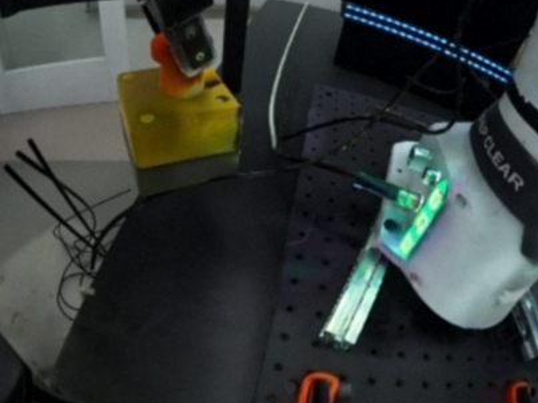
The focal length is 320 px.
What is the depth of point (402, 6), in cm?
48.1
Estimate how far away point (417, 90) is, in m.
0.547
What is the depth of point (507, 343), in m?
0.222
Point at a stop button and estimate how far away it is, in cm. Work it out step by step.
Location: (183, 151)
Edge pixels: (121, 123), (232, 95)
Apparent size = √((232 - 121)² + (123 - 95)²) = 114 px
Actual size ≈ 7.4 cm
Distance = focal length · actual size / apparent size = 320 · 7.4 / 114 = 20.8 cm
